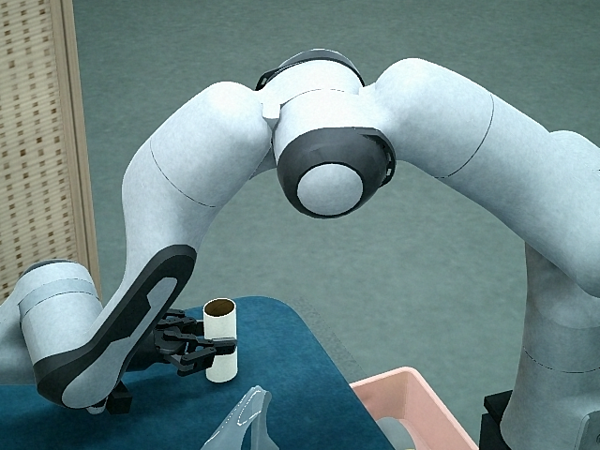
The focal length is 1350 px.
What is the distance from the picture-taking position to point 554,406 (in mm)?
1635

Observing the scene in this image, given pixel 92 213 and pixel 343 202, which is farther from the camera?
pixel 92 213

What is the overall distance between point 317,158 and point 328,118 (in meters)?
0.053

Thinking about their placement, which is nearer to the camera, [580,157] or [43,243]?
[580,157]

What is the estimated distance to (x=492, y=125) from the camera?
55.84 inches

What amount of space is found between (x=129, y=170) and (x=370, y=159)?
0.275 m

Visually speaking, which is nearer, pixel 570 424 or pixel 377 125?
pixel 377 125

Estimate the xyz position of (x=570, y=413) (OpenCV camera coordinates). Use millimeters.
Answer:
(326, 228, 1629)

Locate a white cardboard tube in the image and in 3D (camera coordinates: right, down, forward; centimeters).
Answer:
(214, 324), at (-11.2, 13.0, 175.9)

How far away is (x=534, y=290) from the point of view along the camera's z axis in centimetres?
159.2

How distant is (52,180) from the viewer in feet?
7.875

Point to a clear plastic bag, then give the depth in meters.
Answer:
(243, 411), 1.418 meters

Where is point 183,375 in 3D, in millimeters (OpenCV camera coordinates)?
(-147, 190, 1703)

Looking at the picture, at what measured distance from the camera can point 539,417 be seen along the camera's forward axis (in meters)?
1.653

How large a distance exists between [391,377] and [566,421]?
2.154ft

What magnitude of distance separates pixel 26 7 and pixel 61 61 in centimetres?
12.1

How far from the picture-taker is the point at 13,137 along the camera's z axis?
2.301 meters

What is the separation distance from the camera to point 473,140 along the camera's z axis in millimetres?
1410

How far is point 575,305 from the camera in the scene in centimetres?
156.8
